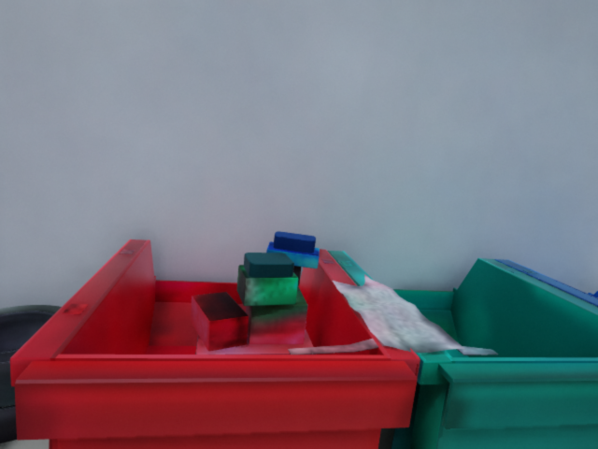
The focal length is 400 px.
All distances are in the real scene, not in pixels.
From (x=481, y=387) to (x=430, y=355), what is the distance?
18 mm

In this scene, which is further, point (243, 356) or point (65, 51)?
point (65, 51)

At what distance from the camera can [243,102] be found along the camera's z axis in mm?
262

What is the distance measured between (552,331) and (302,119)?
0.641 ft

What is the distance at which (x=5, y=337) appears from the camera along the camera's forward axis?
0.691 ft

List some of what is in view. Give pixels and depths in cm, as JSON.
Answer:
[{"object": "blue bin", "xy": [585, 296], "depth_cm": 22.0}, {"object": "blue toy brick", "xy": [308, 255], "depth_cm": 21.1}, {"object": "red toy brick", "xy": [214, 311], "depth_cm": 19.5}, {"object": "green toy brick", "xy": [280, 282], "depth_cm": 19.1}]

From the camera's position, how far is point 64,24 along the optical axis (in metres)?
0.235

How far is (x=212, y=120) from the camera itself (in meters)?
0.261

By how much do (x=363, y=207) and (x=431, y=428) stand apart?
0.171m

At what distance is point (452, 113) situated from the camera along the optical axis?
0.290 meters

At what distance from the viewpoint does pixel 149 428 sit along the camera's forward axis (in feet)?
0.368

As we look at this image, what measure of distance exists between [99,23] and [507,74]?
0.276m

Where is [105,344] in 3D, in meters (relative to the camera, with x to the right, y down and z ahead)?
(-0.078, 0.048, 0.161)

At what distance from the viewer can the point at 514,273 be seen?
25.4 cm

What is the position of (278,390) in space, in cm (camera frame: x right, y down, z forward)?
(-0.6, 4.8, 11.6)

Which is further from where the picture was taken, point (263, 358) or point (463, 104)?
point (463, 104)

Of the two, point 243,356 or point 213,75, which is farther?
point 213,75

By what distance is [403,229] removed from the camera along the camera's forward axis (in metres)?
0.302
